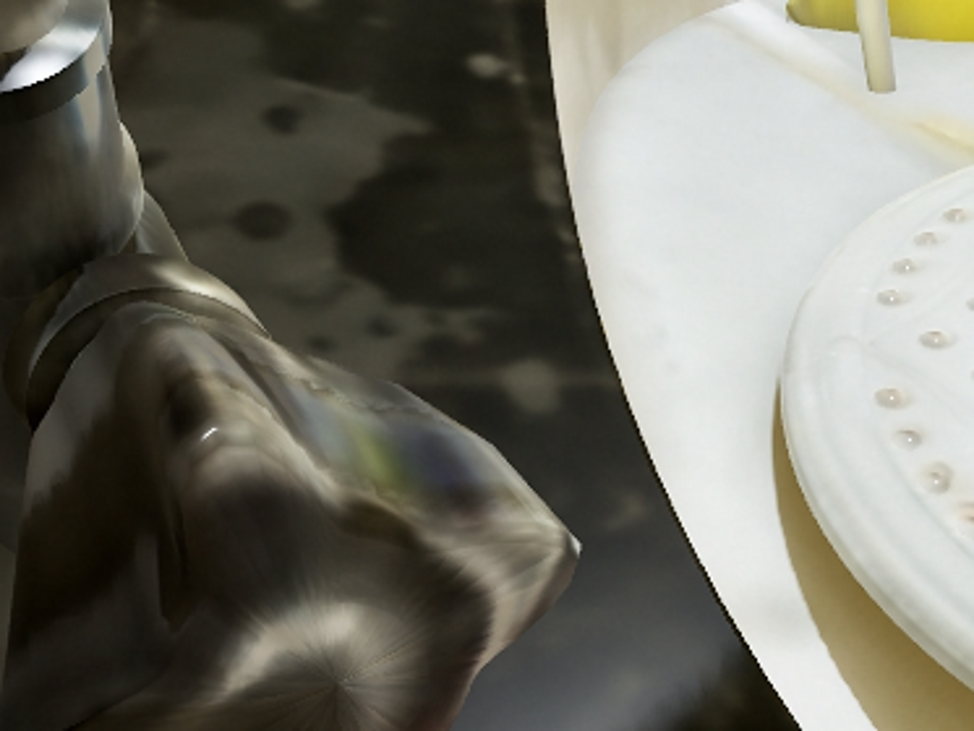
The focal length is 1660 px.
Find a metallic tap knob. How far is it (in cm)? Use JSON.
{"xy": [191, 520], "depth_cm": 10.9}
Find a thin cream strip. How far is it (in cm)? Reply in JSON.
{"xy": [870, 32], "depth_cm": 36.4}
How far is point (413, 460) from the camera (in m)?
0.133
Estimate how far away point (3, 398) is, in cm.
14.8
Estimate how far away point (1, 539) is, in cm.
17.3
